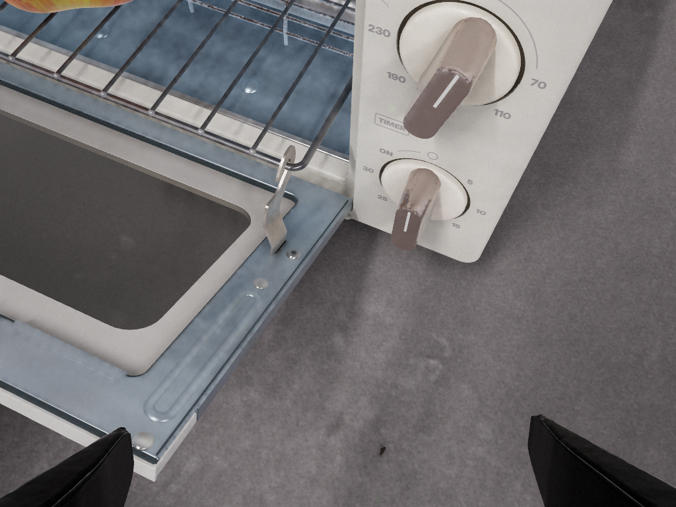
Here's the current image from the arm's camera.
**State how much farther from the camera the oven wire rack at <242, 147> is than pixel <70, 418>. Round it.**
Around 6 centimeters.

**What's the z-distance of pixel <393, 4> from the camera? Round it.**
Around 17 centimeters.

**Determine whether pixel <445, 171> is located at a distance greater than 14 centimeters from the camera. (yes/no)**
Yes.

**What's the distance to pixel <189, 480> from the camera position? Round it.**
Around 27 centimeters.

